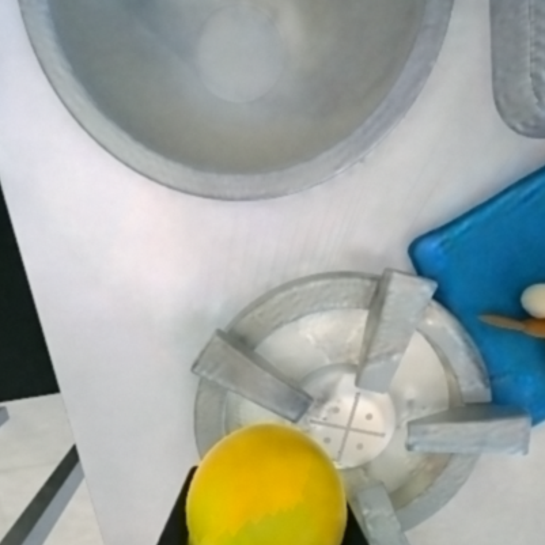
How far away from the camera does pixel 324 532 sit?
65 millimetres

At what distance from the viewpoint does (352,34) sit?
16.5 cm

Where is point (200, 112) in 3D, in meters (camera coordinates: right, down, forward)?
(-0.039, -0.087, 0.180)

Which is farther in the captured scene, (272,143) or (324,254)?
(272,143)

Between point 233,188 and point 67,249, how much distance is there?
0.07 meters

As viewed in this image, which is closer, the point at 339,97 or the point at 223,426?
the point at 223,426

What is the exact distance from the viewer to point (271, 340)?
0.487 feet

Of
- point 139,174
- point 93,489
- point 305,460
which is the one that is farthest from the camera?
point 93,489

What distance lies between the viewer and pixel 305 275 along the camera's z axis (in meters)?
0.15

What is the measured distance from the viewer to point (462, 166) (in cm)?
14.3

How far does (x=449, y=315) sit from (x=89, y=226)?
0.15m

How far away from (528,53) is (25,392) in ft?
2.82

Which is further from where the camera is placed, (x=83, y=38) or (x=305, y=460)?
(x=83, y=38)

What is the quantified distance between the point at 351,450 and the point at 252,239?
0.327ft

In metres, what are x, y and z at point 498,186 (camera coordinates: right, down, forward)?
(0.093, -0.036, 0.145)

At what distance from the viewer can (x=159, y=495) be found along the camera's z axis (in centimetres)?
15.9

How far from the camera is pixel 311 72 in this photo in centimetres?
18.0

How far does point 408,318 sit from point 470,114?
0.09 meters

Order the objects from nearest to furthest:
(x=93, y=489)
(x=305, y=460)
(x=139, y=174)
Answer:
(x=305, y=460) → (x=139, y=174) → (x=93, y=489)

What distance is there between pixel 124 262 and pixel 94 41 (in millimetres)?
99

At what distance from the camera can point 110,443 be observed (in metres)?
0.15

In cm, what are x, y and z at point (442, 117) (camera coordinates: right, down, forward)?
(6.7, -6.2, 13.8)

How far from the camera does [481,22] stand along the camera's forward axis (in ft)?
0.44
